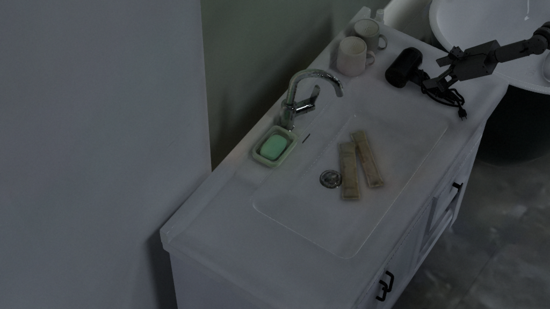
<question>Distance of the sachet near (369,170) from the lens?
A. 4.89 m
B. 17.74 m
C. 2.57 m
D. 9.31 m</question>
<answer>C</answer>
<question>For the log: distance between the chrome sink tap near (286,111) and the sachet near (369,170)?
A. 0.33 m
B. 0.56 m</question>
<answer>A</answer>
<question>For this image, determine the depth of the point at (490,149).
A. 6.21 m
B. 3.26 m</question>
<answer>B</answer>
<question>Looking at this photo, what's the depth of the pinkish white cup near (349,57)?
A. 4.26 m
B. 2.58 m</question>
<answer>B</answer>
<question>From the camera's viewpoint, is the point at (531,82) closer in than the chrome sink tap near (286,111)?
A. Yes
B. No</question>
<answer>B</answer>
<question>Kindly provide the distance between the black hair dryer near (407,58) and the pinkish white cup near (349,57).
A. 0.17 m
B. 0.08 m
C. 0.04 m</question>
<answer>A</answer>
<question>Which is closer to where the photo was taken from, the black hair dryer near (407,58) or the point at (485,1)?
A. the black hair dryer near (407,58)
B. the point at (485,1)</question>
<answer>A</answer>
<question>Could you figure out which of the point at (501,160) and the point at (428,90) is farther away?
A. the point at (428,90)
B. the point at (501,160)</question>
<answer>B</answer>
